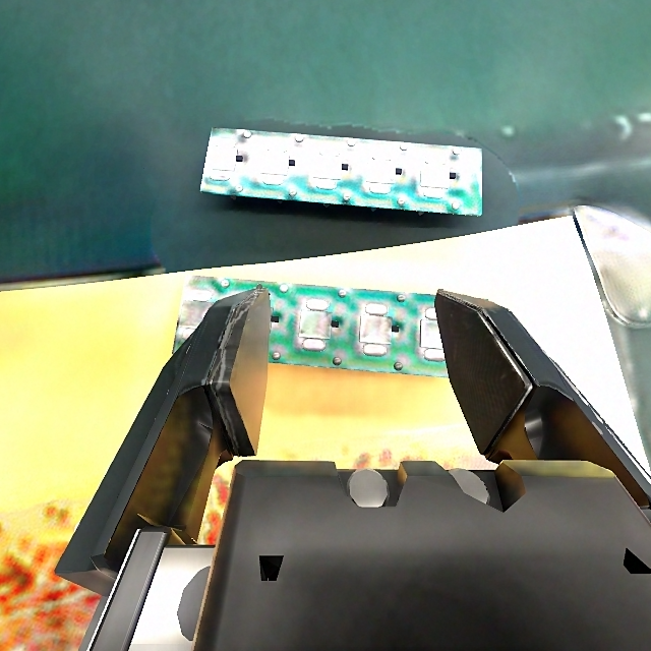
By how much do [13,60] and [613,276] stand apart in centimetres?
42.5

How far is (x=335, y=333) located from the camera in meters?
0.148

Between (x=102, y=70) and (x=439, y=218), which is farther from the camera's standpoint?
(x=102, y=70)

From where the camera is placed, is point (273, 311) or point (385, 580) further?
point (273, 311)

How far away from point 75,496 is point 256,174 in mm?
196

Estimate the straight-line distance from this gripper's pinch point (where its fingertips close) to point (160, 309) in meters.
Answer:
0.128

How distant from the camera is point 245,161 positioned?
16.8 centimetres

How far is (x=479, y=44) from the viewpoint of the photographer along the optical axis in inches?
8.40

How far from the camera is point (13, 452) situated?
15.9 centimetres

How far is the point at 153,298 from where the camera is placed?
7.01 inches

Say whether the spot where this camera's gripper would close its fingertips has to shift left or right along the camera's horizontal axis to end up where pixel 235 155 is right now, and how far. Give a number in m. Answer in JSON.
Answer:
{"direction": "left", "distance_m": 0.059}

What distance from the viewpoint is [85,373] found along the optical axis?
169mm

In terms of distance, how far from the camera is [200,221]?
0.190 m

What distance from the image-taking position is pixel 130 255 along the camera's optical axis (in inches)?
7.32

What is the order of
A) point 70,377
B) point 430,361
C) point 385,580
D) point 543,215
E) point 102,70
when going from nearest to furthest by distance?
point 385,580, point 430,361, point 70,377, point 543,215, point 102,70

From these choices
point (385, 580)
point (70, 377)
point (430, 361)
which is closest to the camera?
point (385, 580)

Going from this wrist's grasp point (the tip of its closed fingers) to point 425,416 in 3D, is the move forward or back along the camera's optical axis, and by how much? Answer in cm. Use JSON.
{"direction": "forward", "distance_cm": 5.9}

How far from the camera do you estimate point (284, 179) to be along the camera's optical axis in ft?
0.545

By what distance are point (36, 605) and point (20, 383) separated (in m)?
0.109

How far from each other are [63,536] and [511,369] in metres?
0.216

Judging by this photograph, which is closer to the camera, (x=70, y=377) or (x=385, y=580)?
(x=385, y=580)

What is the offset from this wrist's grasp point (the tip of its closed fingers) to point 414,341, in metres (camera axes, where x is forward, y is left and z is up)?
(0.042, -0.035, -0.019)

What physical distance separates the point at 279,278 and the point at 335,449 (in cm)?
10.3

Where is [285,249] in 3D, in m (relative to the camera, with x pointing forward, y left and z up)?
(0.186, 0.025, 0.047)

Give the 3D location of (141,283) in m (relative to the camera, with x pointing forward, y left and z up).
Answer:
(0.180, 0.110, 0.025)

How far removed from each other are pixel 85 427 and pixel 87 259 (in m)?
0.100

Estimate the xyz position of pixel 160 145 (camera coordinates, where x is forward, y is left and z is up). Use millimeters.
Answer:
(200, 110, 120)
